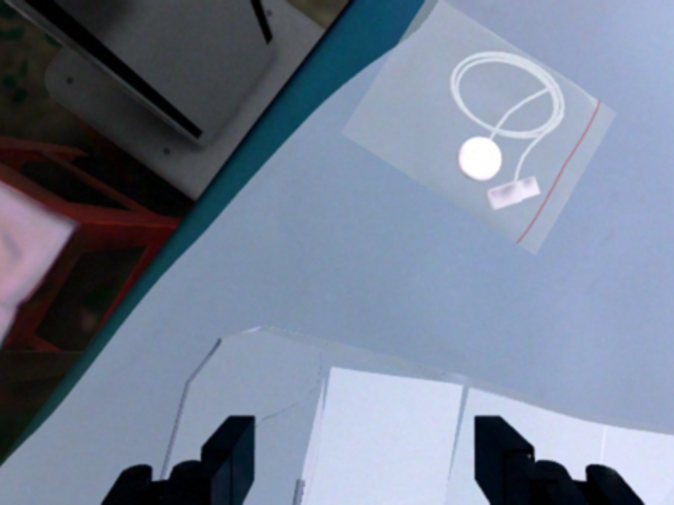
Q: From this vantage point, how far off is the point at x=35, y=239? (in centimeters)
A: 58.7
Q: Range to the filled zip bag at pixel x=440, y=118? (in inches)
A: 10.2
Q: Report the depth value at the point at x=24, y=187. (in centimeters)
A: 63.4
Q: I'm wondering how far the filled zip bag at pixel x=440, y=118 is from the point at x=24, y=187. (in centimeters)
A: 66.1
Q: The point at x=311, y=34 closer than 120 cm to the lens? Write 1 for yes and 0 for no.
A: 1
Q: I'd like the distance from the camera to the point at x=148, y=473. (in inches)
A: 3.4
